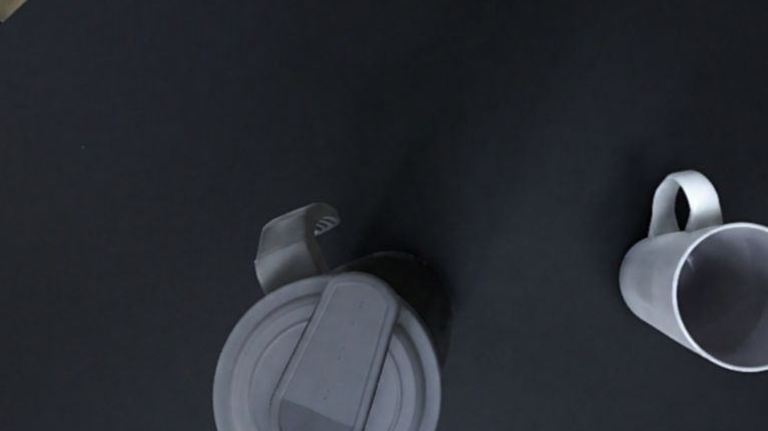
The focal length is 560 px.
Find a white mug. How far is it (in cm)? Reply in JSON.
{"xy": [668, 282], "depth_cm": 32.9}
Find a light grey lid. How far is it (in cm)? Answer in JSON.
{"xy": [328, 407], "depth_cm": 20.7}
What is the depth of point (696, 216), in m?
0.350
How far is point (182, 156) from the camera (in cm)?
45.7
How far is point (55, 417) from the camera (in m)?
0.435
